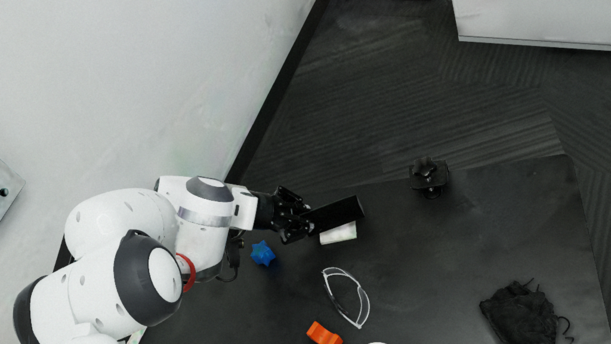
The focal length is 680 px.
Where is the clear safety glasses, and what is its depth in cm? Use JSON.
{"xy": [366, 306], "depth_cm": 131.1}
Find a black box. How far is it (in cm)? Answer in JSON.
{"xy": [344, 207], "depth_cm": 138.8}
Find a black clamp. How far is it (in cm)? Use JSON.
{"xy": [426, 178], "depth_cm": 135.6}
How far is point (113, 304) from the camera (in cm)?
79.0
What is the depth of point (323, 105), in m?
2.818
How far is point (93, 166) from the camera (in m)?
2.018
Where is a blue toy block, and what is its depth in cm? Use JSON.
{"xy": [262, 249], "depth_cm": 144.3}
